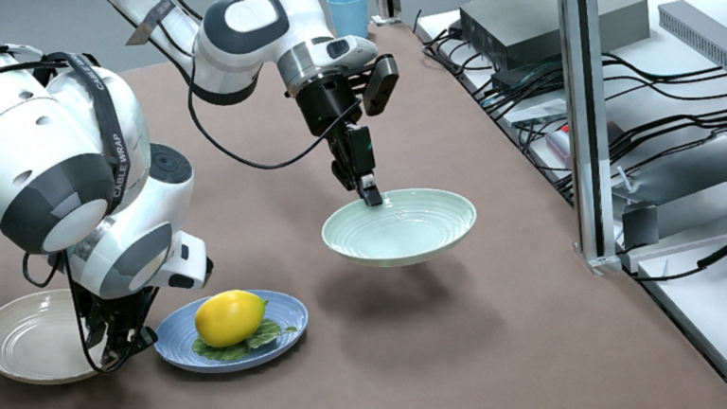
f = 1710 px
Looking at this photo, is the point at (5, 265) farther from the camera than the yellow lemon located at (213, 328)?
(A) Yes
(B) No

A

distance from camera to the green plate located at (359, 227)?
(A) 21 ft
(B) 12 ft
(C) 7 ft

C

Which of these two is further from the camera: the point at (159, 115), the point at (625, 188)?
(A) the point at (159, 115)
(B) the point at (625, 188)

A

From where this photo was taken, how far away is the point at (359, 110)?
(A) 2 ft
(B) 7 ft
(C) 1 ft
(D) 4 ft

B

